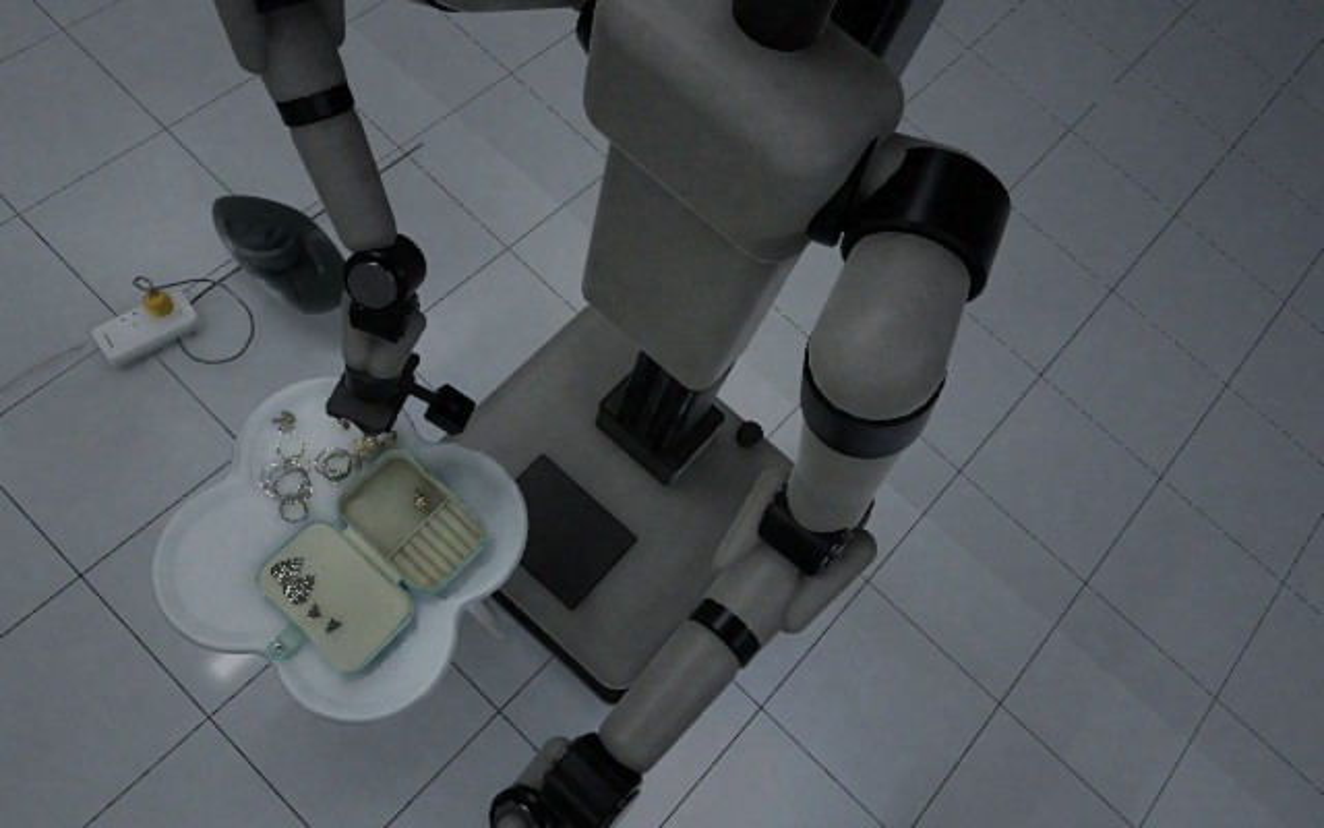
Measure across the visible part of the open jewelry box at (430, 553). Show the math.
Actual size ≈ 9.7 cm
Opposite edges: (407, 577), (469, 515)
Size in the image = sqrt((469 - 407)^2 + (577 - 515)^2) = 88 px
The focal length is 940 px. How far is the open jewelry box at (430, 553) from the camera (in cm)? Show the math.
Distance = focal length * actual size / size in the image = 940 * 9.7 / 88 = 103.6 cm
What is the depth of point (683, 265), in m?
0.778
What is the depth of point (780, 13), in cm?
55.4
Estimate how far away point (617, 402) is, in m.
1.427
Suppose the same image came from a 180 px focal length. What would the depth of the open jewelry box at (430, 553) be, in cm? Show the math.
Distance = focal length * actual size / size in the image = 180 * 9.7 / 88 = 19.8 cm
